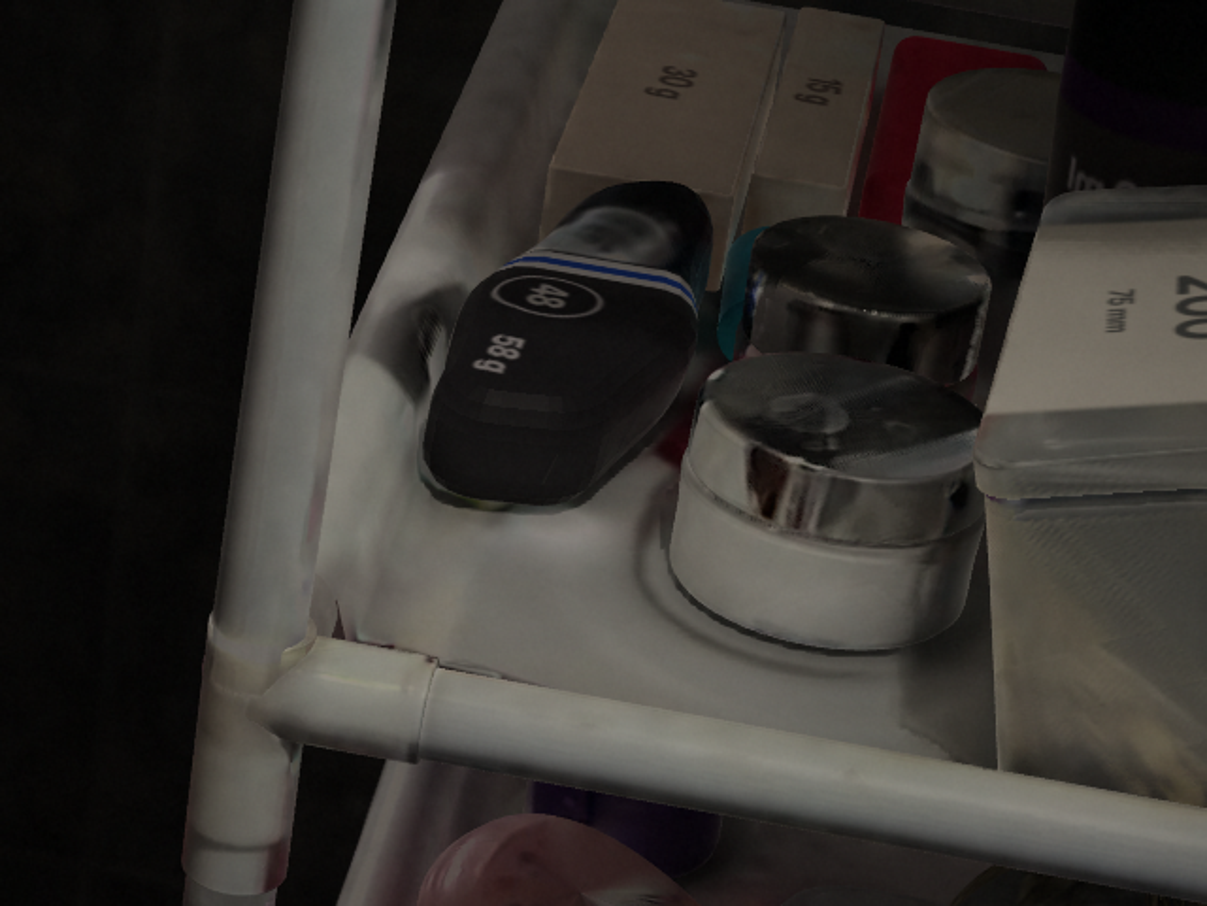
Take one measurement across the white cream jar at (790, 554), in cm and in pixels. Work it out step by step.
True span ≈ 5.6 cm
Endpoints: (673, 531), (967, 591)
Span in pixels = √((967 − 673)² + (591 − 531)²) = 300 px
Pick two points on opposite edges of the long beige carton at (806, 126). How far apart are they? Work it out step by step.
True span ≈ 2.3 cm
Endpoints: (767, 117), (863, 139)
Span in pixels = √((863 − 767)² + (139 − 117)²) = 98 px
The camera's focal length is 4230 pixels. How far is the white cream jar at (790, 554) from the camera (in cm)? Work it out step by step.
Depth = focal length × true span ÷ span in pixels = 4230 × 5.6 ÷ 300 = 79.0 cm
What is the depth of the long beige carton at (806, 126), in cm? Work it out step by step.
Depth = focal length × true span ÷ span in pixels = 4230 × 2.3 ÷ 98 = 99.3 cm
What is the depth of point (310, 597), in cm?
71.3
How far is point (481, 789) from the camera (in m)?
1.160
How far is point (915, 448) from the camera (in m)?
0.785
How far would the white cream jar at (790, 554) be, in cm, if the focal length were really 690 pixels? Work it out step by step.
Depth = focal length × true span ÷ span in pixels = 690 × 5.6 ÷ 300 = 12.9 cm
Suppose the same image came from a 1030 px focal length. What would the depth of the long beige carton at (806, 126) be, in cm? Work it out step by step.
Depth = focal length × true span ÷ span in pixels = 1030 × 2.3 ÷ 98 = 24.2 cm
